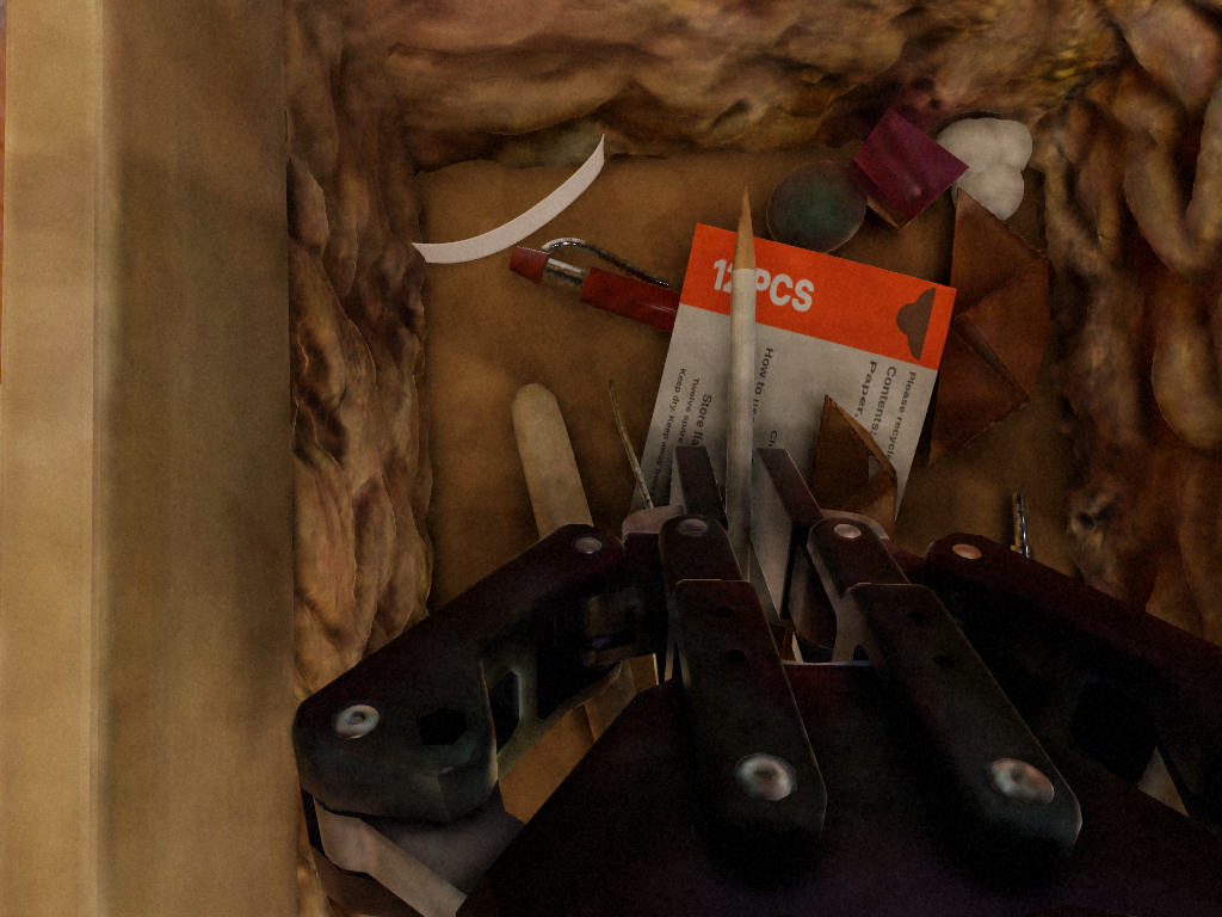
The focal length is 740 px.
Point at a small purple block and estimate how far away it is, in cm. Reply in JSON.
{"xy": [900, 162], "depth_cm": 16.7}
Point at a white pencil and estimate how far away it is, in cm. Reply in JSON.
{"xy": [739, 515], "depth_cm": 17.0}
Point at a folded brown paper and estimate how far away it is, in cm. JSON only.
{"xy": [994, 367], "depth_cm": 17.5}
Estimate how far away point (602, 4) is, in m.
0.139
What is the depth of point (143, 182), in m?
0.085
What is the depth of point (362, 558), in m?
0.144
